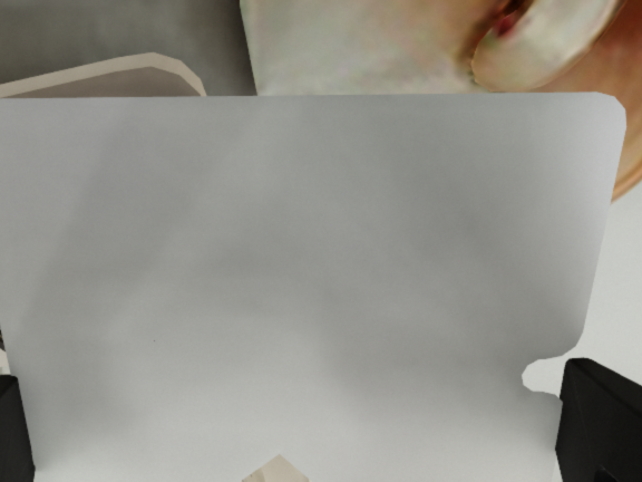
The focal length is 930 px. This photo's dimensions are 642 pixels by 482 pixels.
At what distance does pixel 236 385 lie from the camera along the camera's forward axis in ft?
0.385

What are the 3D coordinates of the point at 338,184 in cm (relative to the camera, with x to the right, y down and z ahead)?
(0.2, -0.6, 10.4)

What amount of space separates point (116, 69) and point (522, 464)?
7.6cm

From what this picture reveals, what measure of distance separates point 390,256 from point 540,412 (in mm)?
32

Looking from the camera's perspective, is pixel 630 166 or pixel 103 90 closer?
pixel 103 90

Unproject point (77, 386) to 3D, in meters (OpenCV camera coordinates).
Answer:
(-0.030, 0.018, 0.116)

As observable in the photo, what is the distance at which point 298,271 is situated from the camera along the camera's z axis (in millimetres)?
110

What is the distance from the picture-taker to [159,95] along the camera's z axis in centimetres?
12.3

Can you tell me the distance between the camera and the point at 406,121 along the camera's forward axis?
0.101 metres

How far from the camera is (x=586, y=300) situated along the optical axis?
11.5 cm

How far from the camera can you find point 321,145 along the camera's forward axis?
10.2 cm

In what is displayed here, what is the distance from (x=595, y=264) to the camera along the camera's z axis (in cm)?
11.3

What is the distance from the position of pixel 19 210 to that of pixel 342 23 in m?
0.059

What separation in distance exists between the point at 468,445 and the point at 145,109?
0.062 meters

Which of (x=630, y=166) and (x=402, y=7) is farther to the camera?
(x=630, y=166)

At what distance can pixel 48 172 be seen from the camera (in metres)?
0.101

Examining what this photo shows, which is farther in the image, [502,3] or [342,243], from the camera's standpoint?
[502,3]

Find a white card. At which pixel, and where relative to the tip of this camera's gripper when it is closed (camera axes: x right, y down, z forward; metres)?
[353,219], offset (0.007, -0.024, -0.016)
